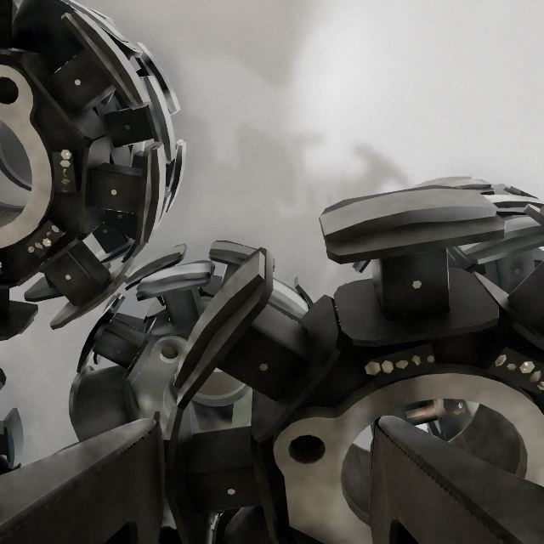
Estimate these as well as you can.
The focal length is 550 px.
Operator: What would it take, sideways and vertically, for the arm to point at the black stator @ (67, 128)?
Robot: 1.8 in to the left and 2.1 in up
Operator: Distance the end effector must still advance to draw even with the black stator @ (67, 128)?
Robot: 1.8 in
